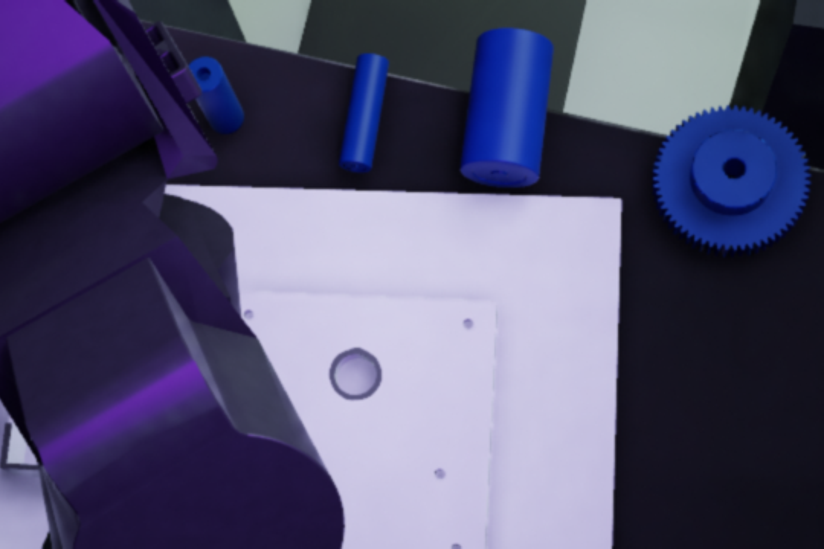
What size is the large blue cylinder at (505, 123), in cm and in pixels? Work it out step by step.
Real size ≈ 6.6 cm
Endpoints: (497, 187), (517, 29)
Size in pixels = √((517 − 497)² + (187 − 29)²) = 159 px
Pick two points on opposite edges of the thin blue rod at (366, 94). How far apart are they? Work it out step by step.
Real size ≈ 5.2 cm
Endpoints: (354, 171), (374, 53)
Size in pixels = √((374 − 354)² + (171 − 53)²) = 120 px
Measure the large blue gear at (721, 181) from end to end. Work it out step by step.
Real size ≈ 6.2 cm
Endpoints: (653, 181), (808, 181)
Size in pixels = 808 − 653 = 155 px
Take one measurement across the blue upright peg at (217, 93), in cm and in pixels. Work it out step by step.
Real size ≈ 1.5 cm
Endpoints: (198, 103), (231, 87)
Size in pixels = √((231 − 198)² + (103 − 87)²) = 37 px
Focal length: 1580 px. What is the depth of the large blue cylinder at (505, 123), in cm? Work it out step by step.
Distance = focal length × real size ÷ size in pixels = 1580 × 6.6 ÷ 159 = 65.6 cm
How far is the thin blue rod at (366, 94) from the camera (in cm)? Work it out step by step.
Distance = focal length × real size ÷ size in pixels = 1580 × 5.2 ÷ 120 = 68.5 cm
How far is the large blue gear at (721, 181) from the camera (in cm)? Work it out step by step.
Distance = focal length × real size ÷ size in pixels = 1580 × 6.2 ÷ 155 = 63.2 cm
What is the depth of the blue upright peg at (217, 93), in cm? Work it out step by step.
Distance = focal length × real size ÷ size in pixels = 1580 × 1.5 ÷ 37 = 64.1 cm
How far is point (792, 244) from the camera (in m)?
0.642
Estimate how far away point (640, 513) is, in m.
0.620
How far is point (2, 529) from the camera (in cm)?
64.5
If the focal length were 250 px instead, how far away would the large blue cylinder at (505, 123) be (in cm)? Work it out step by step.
Distance = focal length × real size ÷ size in pixels = 250 × 6.6 ÷ 159 = 10.4 cm
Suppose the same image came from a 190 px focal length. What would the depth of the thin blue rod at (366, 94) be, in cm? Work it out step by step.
Distance = focal length × real size ÷ size in pixels = 190 × 5.2 ÷ 120 = 8.2 cm
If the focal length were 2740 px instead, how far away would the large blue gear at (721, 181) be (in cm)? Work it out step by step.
Distance = focal length × real size ÷ size in pixels = 2740 × 6.2 ÷ 155 = 109.6 cm
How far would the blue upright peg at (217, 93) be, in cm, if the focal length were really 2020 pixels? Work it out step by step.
Distance = focal length × real size ÷ size in pixels = 2020 × 1.5 ÷ 37 = 81.9 cm
